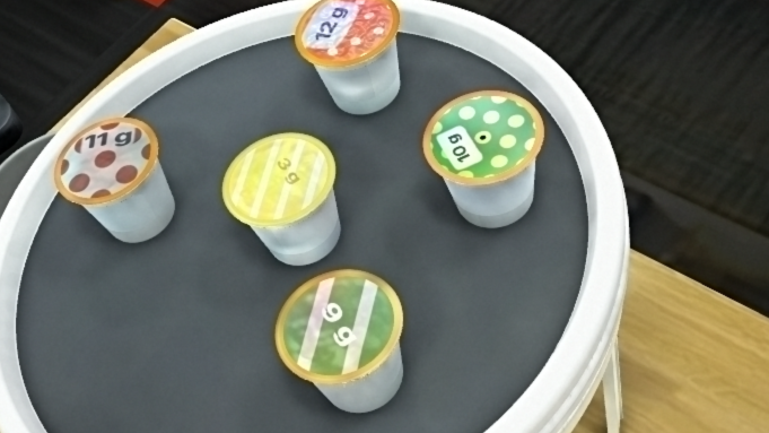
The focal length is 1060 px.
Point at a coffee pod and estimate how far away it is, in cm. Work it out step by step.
Location: (355, 81)
Endpoints: (299, 51), (397, 51)
Apparent span = 397 - 299 = 98 px
Real span ≈ 4.7 cm
Distance = focal length * real span / apparent span = 1060 * 4.7 / 98 = 50.8 cm
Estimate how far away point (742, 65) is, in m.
1.671
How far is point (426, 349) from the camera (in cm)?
44.4
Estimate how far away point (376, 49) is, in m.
0.486
